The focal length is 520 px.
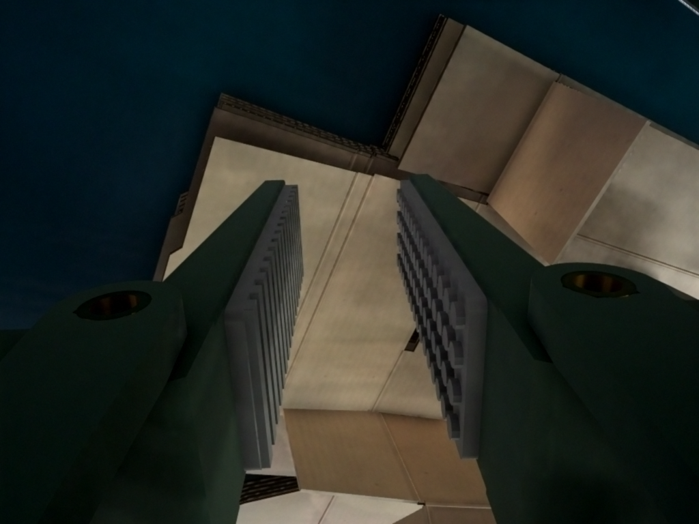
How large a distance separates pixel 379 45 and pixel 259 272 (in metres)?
0.141

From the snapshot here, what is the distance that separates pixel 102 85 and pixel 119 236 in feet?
0.175

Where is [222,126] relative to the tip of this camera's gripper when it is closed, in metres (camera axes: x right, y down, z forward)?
(-0.039, -0.035, 0.041)

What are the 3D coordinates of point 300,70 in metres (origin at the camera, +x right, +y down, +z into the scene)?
(-0.017, -0.066, 0.179)

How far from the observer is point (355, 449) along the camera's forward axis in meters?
0.216

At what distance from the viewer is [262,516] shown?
0.869 ft

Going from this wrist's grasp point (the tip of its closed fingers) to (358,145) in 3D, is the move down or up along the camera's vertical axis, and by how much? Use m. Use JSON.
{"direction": "up", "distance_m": 0.036}

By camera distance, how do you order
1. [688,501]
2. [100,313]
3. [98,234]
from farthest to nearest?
1. [98,234]
2. [100,313]
3. [688,501]

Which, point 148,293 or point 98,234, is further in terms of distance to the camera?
point 98,234

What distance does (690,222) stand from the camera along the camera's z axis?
0.240m

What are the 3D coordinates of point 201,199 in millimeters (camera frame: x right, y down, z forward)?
(-44, -18, 153)

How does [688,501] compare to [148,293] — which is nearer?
[688,501]

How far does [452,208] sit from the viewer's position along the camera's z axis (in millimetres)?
89

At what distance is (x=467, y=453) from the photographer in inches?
2.46

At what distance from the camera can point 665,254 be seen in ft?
0.811

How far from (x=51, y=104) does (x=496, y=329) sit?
166 mm

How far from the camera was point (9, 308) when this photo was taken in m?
0.192

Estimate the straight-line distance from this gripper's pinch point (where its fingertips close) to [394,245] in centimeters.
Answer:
8.0

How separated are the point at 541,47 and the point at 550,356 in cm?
19.0

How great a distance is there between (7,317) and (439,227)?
183 millimetres

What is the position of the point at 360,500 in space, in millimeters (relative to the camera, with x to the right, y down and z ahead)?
(6, 129, 280)

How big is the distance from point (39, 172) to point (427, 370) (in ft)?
0.578

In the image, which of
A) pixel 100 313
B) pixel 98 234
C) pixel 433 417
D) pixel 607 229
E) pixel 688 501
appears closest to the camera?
pixel 688 501

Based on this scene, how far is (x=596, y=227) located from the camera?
22.7 cm

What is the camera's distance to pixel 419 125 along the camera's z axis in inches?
6.78

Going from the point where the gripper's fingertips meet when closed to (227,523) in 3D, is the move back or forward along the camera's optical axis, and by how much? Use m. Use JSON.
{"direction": "back", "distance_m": 0.066}

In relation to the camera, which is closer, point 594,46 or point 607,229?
point 594,46
